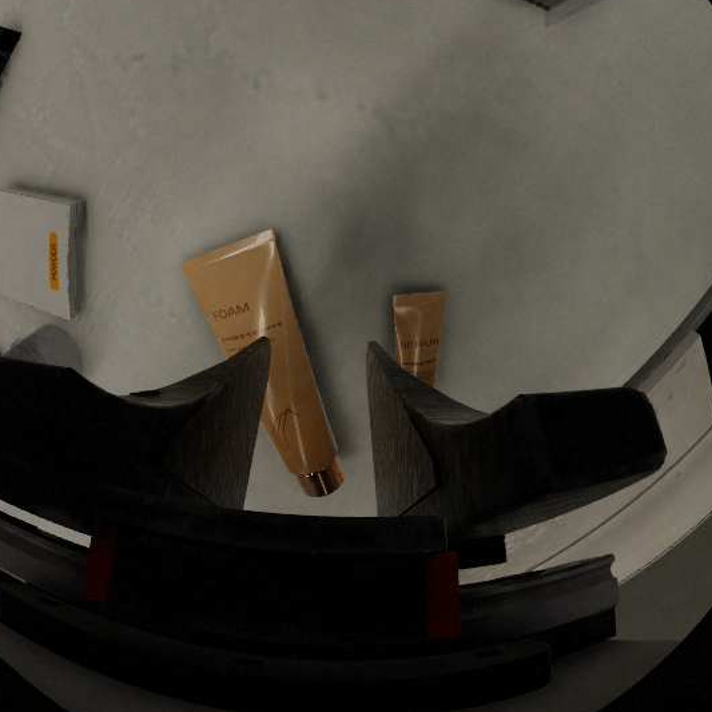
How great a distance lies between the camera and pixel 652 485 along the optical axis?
0.914 feet

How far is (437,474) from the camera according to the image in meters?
0.06

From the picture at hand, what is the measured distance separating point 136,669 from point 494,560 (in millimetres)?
71

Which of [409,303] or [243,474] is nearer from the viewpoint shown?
[243,474]

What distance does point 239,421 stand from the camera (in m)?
0.11

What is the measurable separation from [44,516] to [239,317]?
15.9 cm

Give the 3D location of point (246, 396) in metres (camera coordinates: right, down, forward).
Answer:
(-0.034, 0.013, 0.113)

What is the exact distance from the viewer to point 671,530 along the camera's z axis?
352 millimetres

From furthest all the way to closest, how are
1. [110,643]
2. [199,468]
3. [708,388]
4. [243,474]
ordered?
[708,388] > [243,474] > [199,468] > [110,643]

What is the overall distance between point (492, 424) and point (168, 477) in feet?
0.18

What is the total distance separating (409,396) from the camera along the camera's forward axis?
0.09 metres

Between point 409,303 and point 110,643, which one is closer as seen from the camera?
point 110,643

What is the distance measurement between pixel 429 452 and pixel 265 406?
0.460 feet

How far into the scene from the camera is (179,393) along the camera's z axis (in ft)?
0.26

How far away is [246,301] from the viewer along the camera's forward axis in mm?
173

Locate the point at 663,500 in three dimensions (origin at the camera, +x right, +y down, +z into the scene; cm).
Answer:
(33.5, 17.2, 29.8)

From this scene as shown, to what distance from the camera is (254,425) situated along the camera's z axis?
128mm

